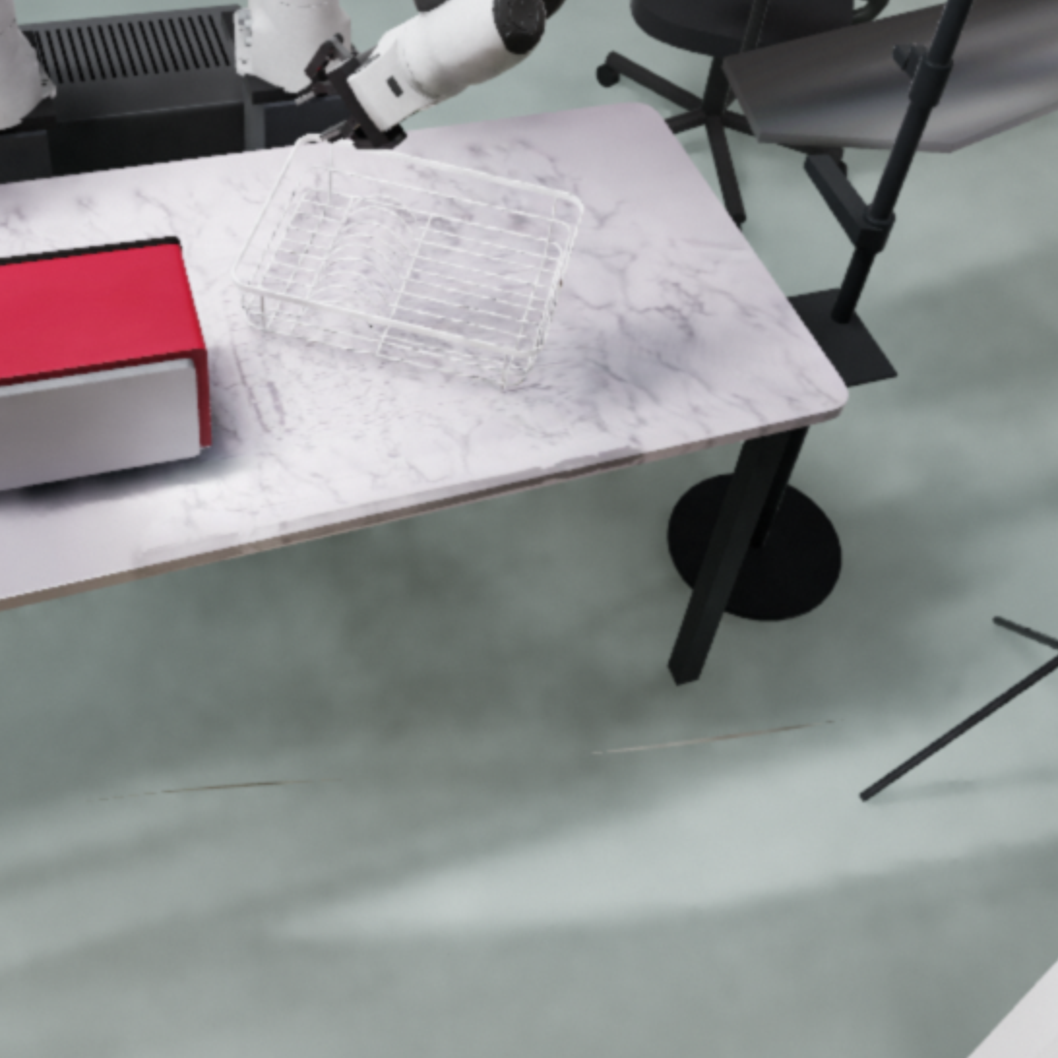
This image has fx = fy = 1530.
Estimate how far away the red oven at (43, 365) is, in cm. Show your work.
Physical size ≈ 25.4 cm
Endpoints: (29, 253), (58, 480)
Apparent size = √((58 − 29)² + (480 − 253)²) = 229 px
Distance = focal length × physical size / apparent size = 1530 × 25.4 / 229 = 169.7 cm
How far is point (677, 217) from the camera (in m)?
2.21
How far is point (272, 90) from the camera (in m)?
2.24
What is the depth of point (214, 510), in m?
1.74
